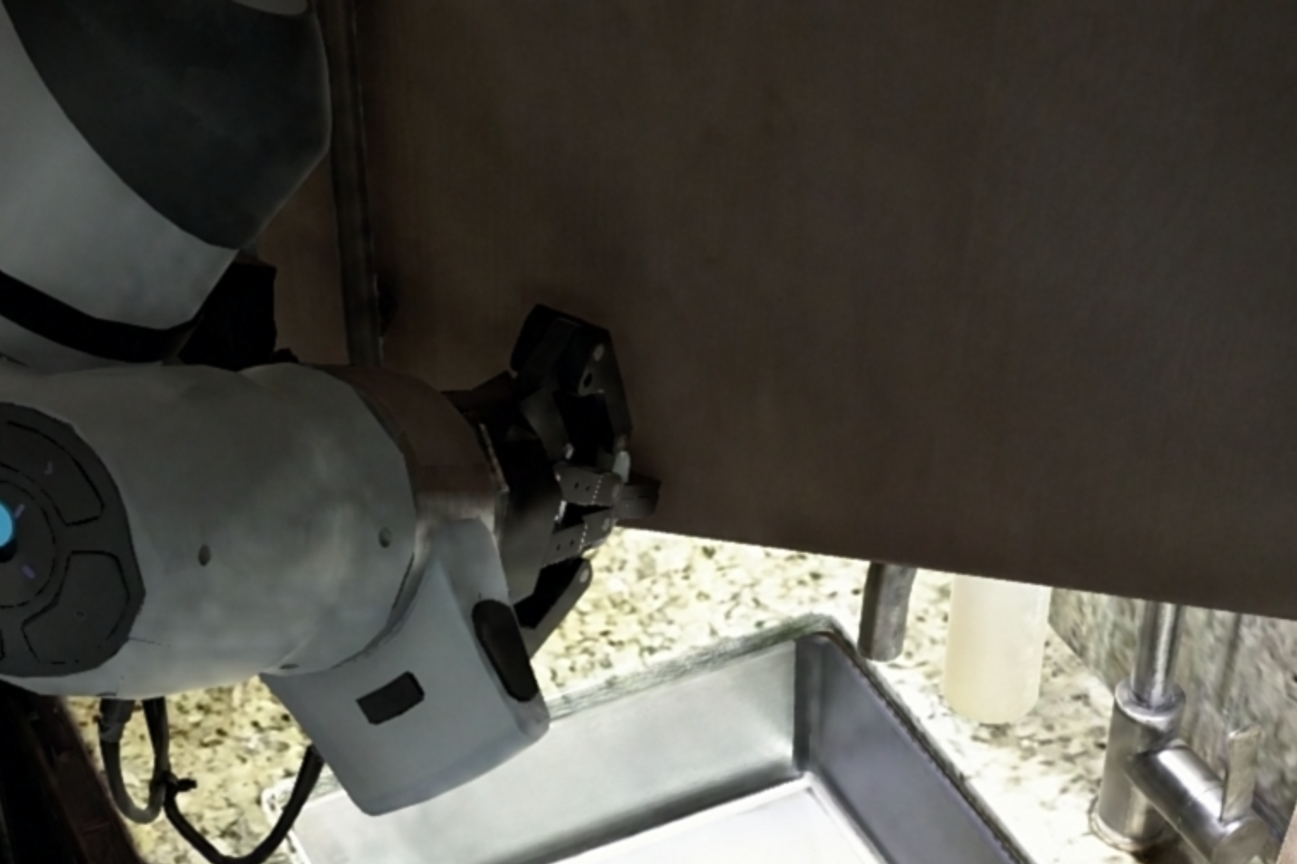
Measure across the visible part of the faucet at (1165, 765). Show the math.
True size: about 7.0 cm
Edges: (1105, 755), (1218, 775)
Size in the image = sqrt((1218 - 1105)^2 + (775 - 755)^2) = 115 px
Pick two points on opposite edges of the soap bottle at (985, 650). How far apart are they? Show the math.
True size: about 5.9 cm
Edges: (946, 645), (1041, 657)
Size in the image = sqrt((1041 - 946)^2 + (657 - 645)^2) = 96 px
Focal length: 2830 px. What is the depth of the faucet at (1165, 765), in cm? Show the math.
Depth = focal length * true size / size in the image = 2830 * 7.0 / 115 = 172.3 cm
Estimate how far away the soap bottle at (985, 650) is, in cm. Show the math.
Depth = focal length * true size / size in the image = 2830 * 5.9 / 96 = 173.9 cm
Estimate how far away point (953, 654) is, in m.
1.755
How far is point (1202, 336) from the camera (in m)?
0.906
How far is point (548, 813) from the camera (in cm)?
188.0
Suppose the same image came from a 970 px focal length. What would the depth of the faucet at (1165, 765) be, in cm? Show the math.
Depth = focal length * true size / size in the image = 970 * 7.0 / 115 = 59.0 cm
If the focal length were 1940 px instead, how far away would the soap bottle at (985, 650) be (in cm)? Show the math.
Depth = focal length * true size / size in the image = 1940 * 5.9 / 96 = 119.2 cm
